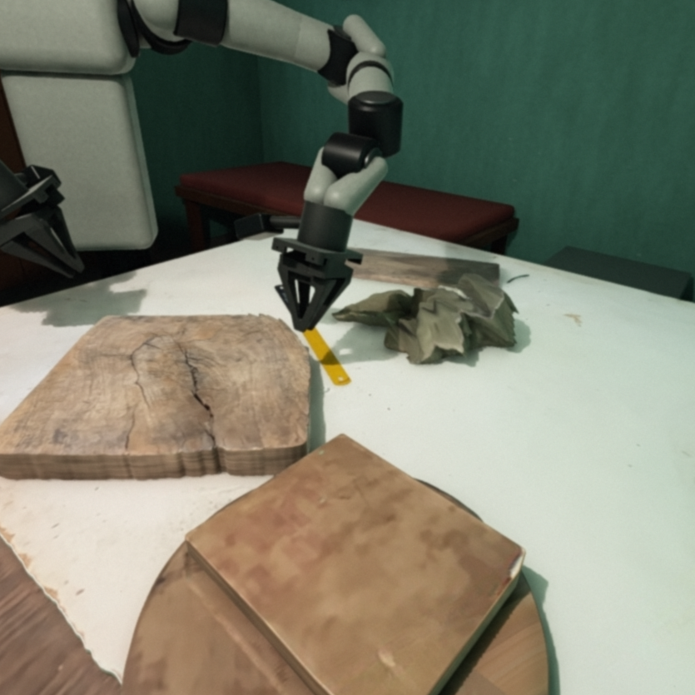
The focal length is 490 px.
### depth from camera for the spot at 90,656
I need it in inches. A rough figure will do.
13

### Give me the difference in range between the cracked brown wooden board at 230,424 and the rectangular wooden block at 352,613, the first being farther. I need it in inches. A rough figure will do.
7

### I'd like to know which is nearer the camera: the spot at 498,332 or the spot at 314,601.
spot at 314,601

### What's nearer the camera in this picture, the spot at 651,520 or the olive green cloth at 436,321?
spot at 651,520

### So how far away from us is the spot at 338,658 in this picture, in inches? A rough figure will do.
11

